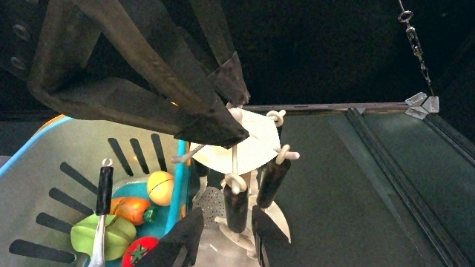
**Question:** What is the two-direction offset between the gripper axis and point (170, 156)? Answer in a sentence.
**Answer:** To center point (170, 156) on the tool axis, the gripper moves 0.10 metres left and 0.08 metres down.

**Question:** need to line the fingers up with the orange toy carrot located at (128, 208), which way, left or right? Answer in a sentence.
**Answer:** In the photo, the orange toy carrot located at (128, 208) is found to the left of the gripper.

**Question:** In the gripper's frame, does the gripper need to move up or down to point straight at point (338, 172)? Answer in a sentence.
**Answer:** To aim directly at point (338, 172), the end effector must shift, in its own frame, down.

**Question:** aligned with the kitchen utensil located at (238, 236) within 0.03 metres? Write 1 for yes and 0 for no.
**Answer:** 0

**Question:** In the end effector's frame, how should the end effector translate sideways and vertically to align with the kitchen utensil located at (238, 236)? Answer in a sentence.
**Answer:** The in-plane displacement from the gripper axis to the kitchen utensil located at (238, 236) amounts to 0.01 metres right and 0.05 metres down.

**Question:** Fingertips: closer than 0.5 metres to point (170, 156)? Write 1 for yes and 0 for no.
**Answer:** 1

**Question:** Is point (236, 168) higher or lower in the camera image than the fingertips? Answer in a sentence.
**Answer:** In the camera image, point (236, 168) appears higher than the fingertips.

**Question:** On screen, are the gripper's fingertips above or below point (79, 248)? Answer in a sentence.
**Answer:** In the image, the gripper's fingertips are above point (79, 248).

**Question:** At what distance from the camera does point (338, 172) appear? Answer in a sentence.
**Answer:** In this image, the depth of point (338, 172) is roughly 0.33 metres.

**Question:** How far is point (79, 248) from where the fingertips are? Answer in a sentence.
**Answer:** Measured from the fingertips, point (79, 248) is 0.22 metres away.

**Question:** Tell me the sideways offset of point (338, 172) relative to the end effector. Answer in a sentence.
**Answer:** Laterally, point (338, 172) lies away from the gripper tips by 0.18 metres right.

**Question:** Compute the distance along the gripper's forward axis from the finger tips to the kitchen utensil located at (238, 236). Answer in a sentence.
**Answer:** The forward distance from the fingertips along the tool axis to the kitchen utensil located at (238, 236) is 0.01 metres.

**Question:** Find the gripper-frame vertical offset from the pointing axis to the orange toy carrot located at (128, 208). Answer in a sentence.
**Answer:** In the gripper frame, the vertical correction needed to align with the orange toy carrot located at (128, 208) is 0.11 metres down.

